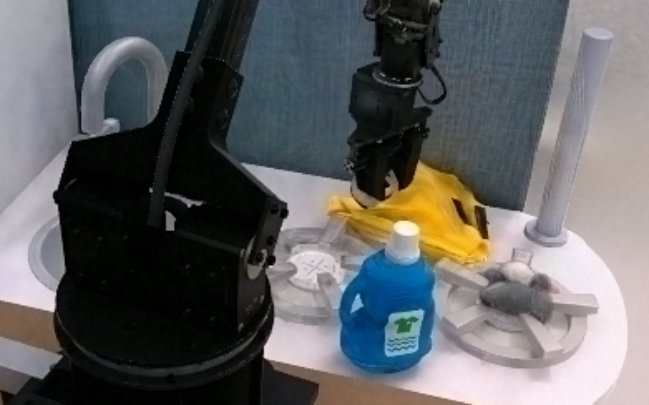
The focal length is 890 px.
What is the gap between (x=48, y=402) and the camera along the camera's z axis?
38.9 centimetres

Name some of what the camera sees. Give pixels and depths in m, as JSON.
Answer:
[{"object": "grey plush toy", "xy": [520, 284], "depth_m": 0.729}, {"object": "blue detergent bottle", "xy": [400, 336], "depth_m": 0.661}, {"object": "spout", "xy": [143, 48], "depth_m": 0.790}]

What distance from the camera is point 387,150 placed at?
73.0 cm

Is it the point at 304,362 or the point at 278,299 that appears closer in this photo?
the point at 304,362

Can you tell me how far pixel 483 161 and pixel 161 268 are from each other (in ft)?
1.83

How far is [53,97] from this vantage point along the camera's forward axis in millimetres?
894

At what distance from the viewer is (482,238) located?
2.740 feet

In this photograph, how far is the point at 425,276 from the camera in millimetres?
645

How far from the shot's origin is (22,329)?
0.55 meters

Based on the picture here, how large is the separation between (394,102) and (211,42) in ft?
1.11

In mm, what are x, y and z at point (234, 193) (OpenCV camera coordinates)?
(-38, -4, 371)

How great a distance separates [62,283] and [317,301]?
0.36 metres

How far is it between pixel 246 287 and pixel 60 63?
593 millimetres

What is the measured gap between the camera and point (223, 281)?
1.212 ft

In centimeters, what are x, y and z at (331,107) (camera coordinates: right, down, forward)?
(0.6, -9.4, 88.8)

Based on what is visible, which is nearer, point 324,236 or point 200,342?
point 200,342

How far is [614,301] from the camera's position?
0.79m
